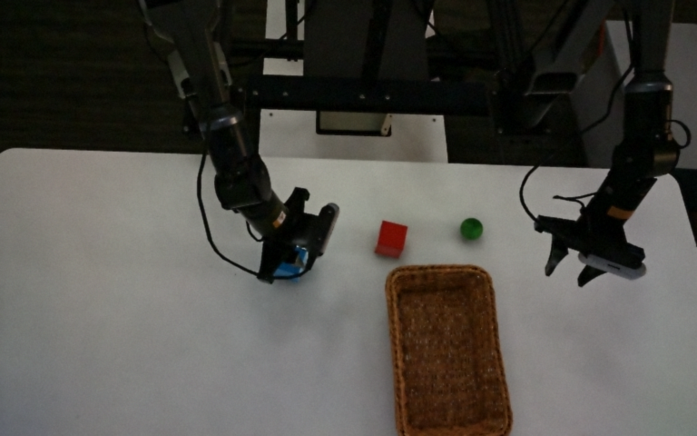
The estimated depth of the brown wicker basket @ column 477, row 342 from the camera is 96.2 centimeters.
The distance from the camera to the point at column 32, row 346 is 92.1 centimeters.
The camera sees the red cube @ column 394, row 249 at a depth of 100.4 centimeters.
